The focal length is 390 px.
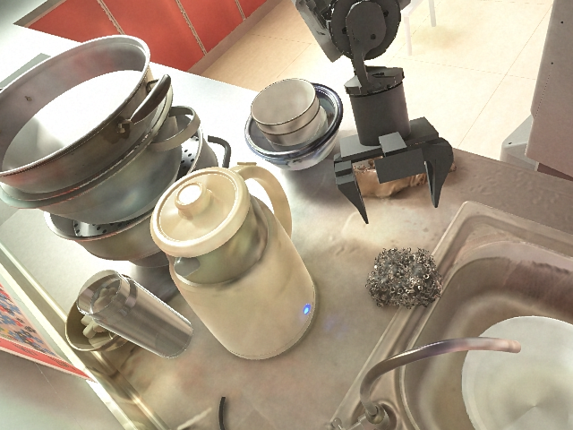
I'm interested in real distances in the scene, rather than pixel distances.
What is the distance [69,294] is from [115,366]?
0.20m

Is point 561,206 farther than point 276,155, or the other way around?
point 276,155

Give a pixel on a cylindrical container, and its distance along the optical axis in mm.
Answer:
(146, 331), 513 mm

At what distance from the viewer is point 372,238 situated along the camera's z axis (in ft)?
1.95

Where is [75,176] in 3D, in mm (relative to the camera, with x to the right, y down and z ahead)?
(-256, -47, 491)

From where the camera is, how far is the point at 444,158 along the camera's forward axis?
402 mm

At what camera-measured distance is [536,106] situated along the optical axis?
751mm

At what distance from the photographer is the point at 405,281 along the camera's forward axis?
0.49 metres

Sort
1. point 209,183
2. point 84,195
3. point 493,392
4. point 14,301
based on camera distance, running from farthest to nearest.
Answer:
point 14,301 → point 493,392 → point 84,195 → point 209,183

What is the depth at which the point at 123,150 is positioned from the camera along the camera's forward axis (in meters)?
0.51

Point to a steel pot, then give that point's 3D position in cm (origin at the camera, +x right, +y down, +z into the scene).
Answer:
(124, 199), at (-22.0, -2.1, 54.6)

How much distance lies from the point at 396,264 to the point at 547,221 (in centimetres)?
22.1

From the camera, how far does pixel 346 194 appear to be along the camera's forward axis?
1.426 ft

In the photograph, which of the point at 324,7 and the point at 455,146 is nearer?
the point at 324,7

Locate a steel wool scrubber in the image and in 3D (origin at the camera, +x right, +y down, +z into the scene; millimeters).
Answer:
(395, 269), at (145, 72, 513)

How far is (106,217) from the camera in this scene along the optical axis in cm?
56.8

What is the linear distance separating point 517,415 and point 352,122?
55.3cm

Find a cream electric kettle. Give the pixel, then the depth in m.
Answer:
(205, 228), 0.388 m

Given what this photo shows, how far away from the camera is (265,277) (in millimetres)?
431

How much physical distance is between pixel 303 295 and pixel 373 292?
0.10 metres

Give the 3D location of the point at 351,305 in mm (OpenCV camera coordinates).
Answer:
(91, 127, 542)

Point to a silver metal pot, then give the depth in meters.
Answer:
(100,82), 0.630 meters
